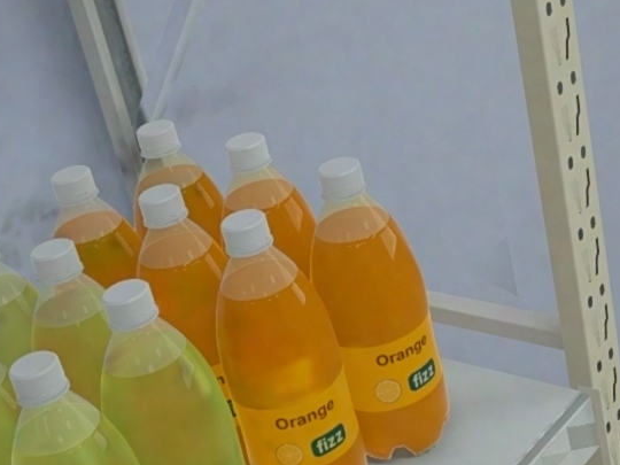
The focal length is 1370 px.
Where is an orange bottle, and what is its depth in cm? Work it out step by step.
Location: (308, 442)
Endpoints: (225, 380), (339, 350)
Size in the image = sqrt((339 - 225)^2 + (380 - 350)^2) = 118 px
True size ≈ 8.2 cm
Distance from the camera = focal length * true size / size in the image = 1370 * 8.2 / 118 = 95.2 cm
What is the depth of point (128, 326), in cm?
85.8
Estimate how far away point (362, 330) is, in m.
0.986
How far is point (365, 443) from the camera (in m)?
1.039
